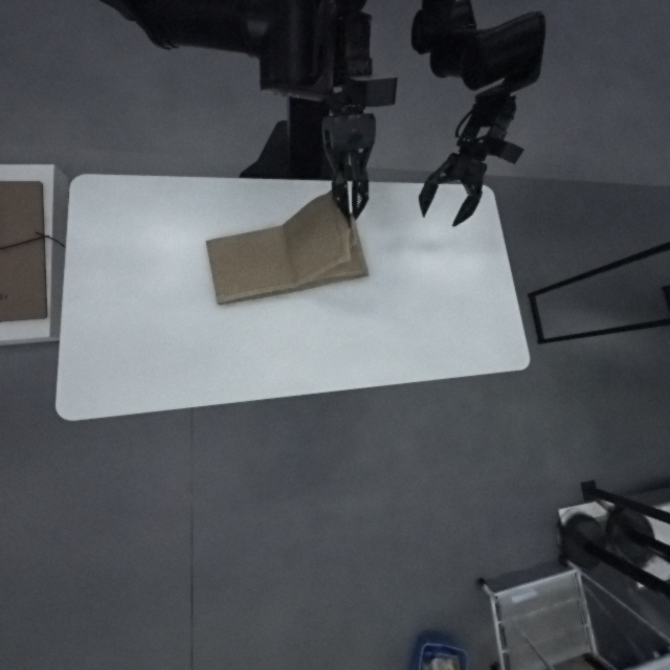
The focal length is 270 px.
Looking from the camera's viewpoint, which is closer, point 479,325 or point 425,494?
point 479,325

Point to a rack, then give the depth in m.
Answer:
(517, 602), 1.367 m

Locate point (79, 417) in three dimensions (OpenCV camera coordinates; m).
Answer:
(-0.552, 0.177, 0.583)

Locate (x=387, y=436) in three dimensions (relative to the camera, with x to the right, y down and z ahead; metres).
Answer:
(0.289, 0.552, 1.476)

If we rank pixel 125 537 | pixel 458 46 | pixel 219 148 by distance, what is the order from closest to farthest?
pixel 458 46 → pixel 125 537 → pixel 219 148

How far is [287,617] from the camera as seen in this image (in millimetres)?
1256

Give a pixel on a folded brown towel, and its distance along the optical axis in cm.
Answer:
(322, 239), 60.8 cm

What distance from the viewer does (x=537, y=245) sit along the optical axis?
6.143ft

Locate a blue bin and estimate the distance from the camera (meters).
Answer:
(440, 641), 1.306 meters

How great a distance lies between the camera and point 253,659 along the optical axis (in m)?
1.208

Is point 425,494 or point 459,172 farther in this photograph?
point 425,494

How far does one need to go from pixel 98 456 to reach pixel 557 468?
245.2 centimetres

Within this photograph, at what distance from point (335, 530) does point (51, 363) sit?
157.5cm

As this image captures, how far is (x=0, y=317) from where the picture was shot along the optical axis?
117.0cm

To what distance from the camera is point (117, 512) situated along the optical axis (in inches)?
47.73

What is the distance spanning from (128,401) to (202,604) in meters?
1.226

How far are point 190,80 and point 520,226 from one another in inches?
91.15

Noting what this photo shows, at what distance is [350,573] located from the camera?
1332 millimetres

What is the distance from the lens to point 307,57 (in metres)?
0.379

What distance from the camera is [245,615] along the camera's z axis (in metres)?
1.230
